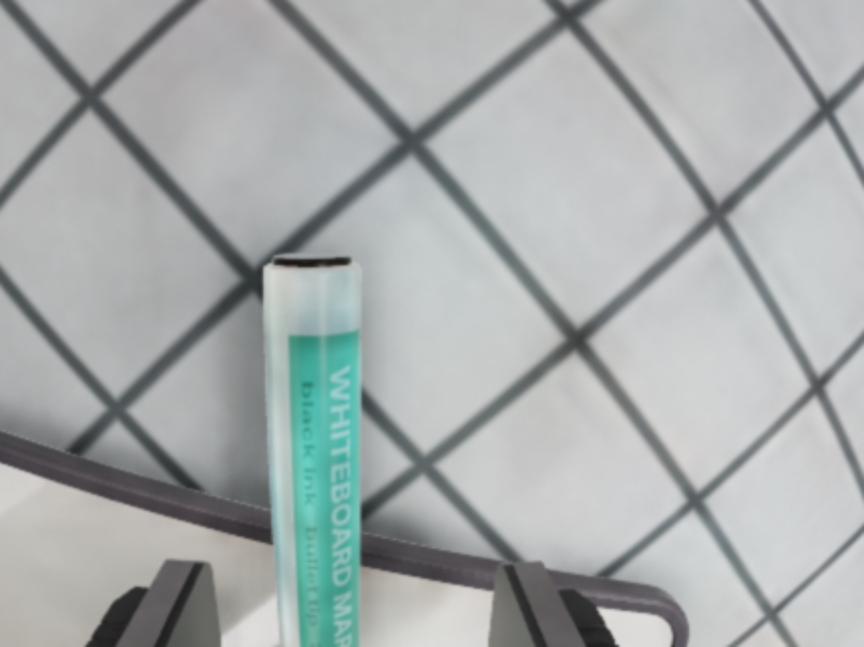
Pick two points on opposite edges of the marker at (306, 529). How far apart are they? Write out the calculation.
Real size ≈ 1.4 cm
Endpoints: (273, 529), (359, 529)
Size in pixels = 359 - 273 = 86 px
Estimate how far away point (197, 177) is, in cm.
11.0
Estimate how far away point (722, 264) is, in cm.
11.3
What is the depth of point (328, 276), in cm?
9.2
